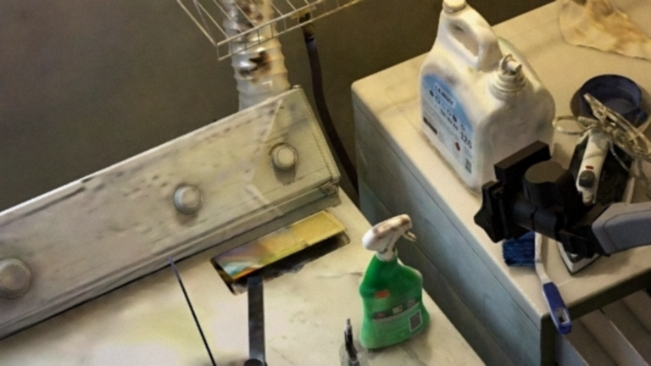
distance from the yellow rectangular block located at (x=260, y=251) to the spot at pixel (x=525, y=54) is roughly 0.62 m
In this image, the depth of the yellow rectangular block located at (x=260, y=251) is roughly 3.92 m.
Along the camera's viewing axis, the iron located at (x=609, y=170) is 3.81 m out.
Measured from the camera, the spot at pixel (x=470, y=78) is 3.82 m away.
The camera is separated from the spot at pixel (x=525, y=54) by 4.13 m.
